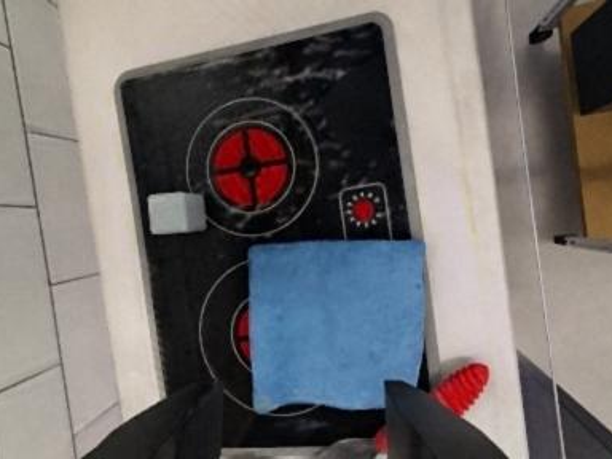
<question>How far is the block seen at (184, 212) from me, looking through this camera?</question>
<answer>Approximately 18.2cm.</answer>
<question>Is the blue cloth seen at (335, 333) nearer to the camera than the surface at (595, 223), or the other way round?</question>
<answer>The blue cloth seen at (335, 333).</answer>
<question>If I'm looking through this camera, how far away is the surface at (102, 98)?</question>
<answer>Approximately 22.4cm.</answer>
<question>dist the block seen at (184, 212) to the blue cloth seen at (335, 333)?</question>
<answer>Approximately 11.8cm.</answer>
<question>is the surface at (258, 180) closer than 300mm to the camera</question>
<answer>Yes.</answer>
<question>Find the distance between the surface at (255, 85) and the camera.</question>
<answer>Approximately 19.5cm.</answer>
